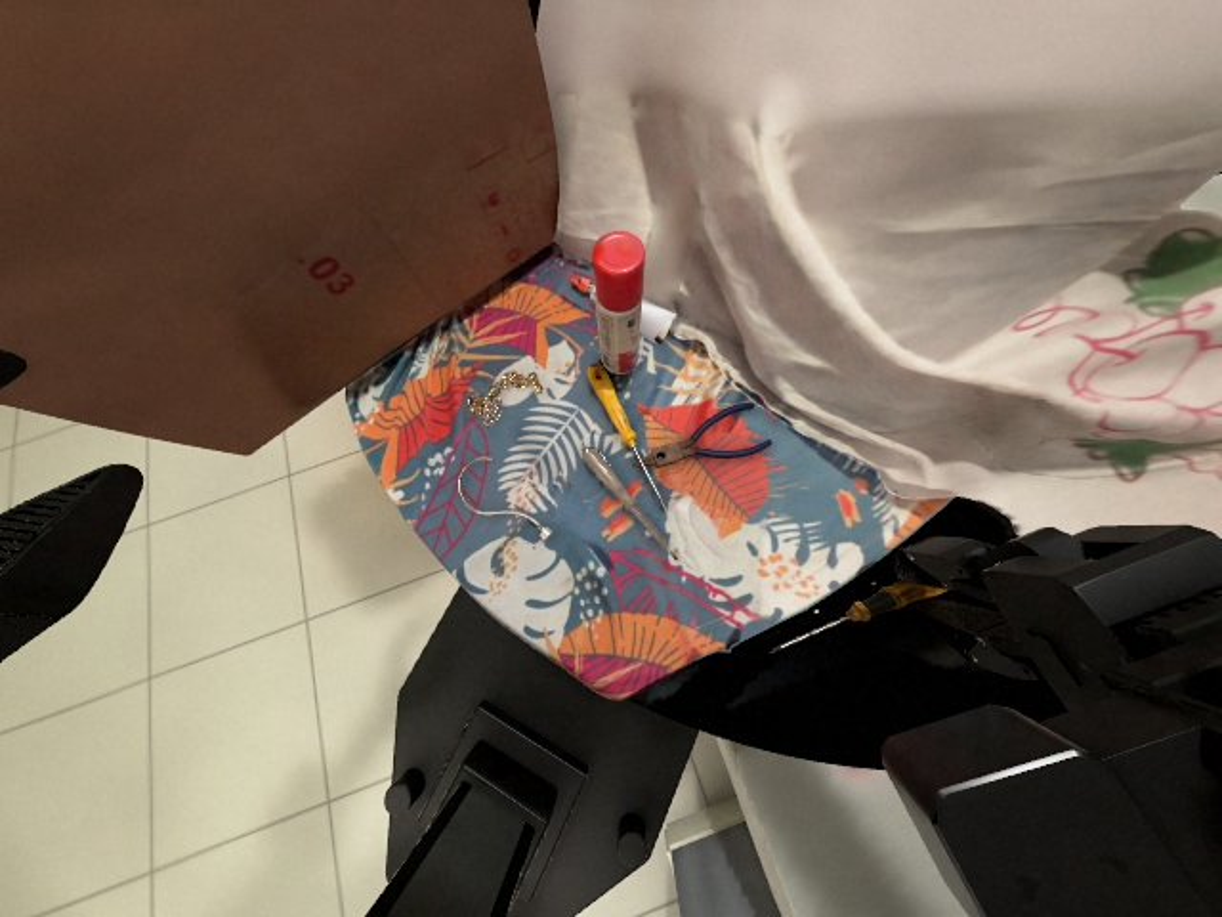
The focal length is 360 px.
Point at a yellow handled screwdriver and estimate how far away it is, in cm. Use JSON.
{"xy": [602, 386], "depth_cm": 34.9}
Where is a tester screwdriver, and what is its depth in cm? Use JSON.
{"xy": [623, 495], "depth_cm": 32.4}
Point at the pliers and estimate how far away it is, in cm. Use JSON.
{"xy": [674, 449], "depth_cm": 33.6}
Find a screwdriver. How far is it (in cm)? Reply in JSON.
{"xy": [886, 597], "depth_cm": 28.2}
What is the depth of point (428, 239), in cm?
29.8
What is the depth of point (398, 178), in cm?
25.1
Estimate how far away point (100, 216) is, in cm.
18.4
